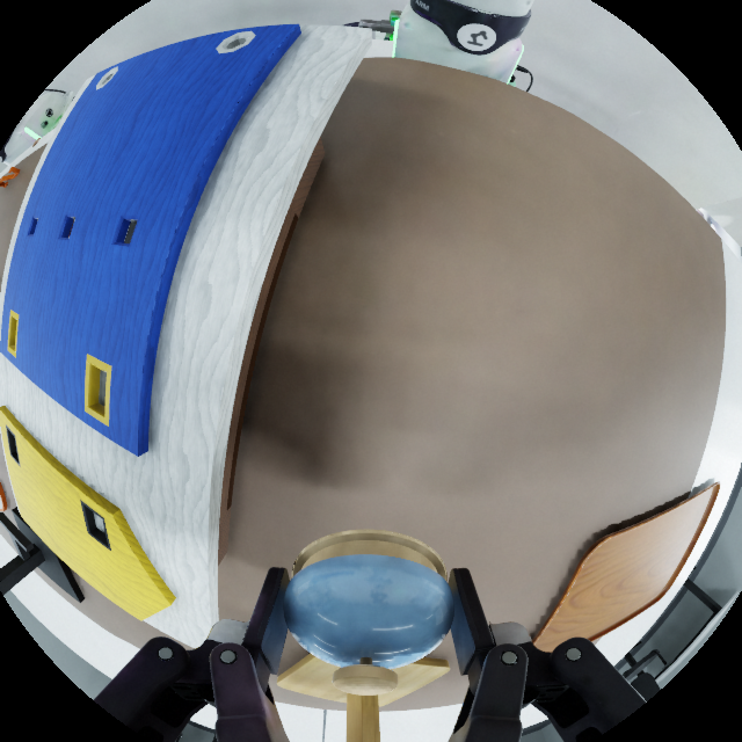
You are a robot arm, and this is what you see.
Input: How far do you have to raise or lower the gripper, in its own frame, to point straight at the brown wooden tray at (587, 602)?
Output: 0.226 m down
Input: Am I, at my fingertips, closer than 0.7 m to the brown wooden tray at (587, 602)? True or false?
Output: true
